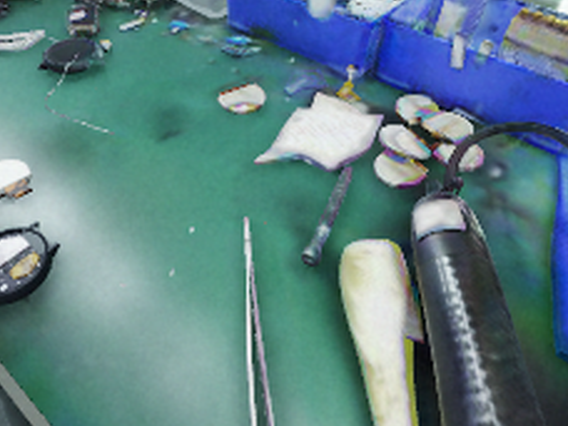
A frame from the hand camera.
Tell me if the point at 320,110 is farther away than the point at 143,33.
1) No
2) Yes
1

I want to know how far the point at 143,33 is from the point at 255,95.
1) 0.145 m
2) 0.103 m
1

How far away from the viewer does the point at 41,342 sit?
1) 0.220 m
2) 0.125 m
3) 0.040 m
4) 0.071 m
1

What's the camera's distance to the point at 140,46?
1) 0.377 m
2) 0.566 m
1

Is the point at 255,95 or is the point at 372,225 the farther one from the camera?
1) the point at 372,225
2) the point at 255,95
2

